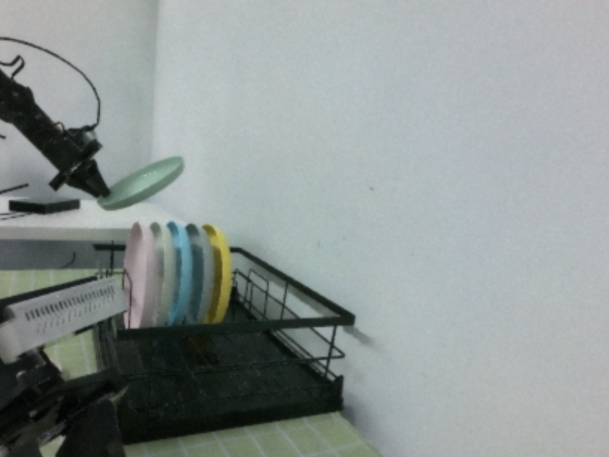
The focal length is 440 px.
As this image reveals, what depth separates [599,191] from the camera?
0.38 metres

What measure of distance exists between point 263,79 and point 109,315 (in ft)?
2.38

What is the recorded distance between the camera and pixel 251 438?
483 millimetres

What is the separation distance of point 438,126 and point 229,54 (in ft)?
2.30

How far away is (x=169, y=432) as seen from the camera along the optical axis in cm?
45.6

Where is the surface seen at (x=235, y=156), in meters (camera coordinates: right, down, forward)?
(-0.164, -0.166, 1.008)

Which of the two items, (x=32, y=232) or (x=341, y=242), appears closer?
(x=341, y=242)

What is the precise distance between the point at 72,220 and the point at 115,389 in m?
1.01

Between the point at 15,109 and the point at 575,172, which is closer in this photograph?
the point at 575,172

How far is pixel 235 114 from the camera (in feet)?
3.32

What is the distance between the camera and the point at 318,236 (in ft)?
2.31

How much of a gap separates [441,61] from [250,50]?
0.55m

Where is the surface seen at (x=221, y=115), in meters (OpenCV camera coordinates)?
(-0.211, -0.281, 1.088)

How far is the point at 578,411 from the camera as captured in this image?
1.253ft

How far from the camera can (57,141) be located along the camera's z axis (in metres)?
0.75

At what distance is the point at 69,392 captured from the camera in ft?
0.84
